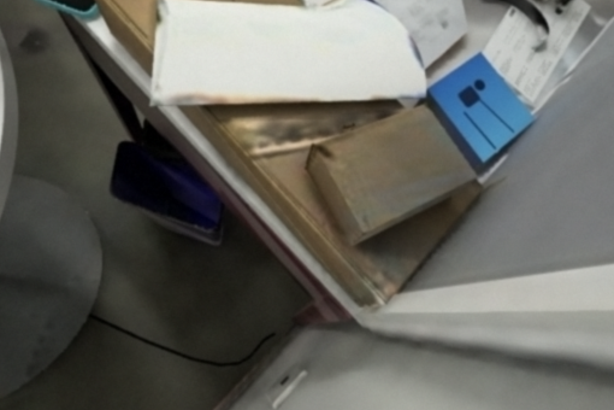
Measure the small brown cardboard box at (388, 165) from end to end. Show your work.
Actual size ≈ 13.6 cm
Endpoints: (322, 199), (448, 136)
Size in pixels = √((448 − 322)² + (199 − 136)²) = 141 px
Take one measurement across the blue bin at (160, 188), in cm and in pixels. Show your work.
Actual size ≈ 26.4 cm
Endpoints: (114, 164), (222, 227)
Size in pixels = √((222 − 114)² + (227 − 164)²) = 125 px
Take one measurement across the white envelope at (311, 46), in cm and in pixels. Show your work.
Actual size ≈ 28.6 cm
Endpoints: (154, 52), (415, 43)
Size in pixels = √((415 − 154)² + (52 − 43)²) = 261 px
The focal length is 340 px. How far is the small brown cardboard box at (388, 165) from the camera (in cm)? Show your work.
Distance = focal length × actual size ÷ size in pixels = 340 × 13.6 ÷ 141 = 32.8 cm
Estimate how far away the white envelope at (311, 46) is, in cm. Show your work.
Distance = focal length × actual size ÷ size in pixels = 340 × 28.6 ÷ 261 = 37.3 cm
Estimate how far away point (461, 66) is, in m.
0.488
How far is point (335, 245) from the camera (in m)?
0.316
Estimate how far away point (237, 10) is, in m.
0.366
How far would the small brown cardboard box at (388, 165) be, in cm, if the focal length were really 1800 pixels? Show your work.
Distance = focal length × actual size ÷ size in pixels = 1800 × 13.6 ÷ 141 = 173.6 cm
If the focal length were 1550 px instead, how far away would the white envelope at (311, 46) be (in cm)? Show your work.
Distance = focal length × actual size ÷ size in pixels = 1550 × 28.6 ÷ 261 = 169.8 cm
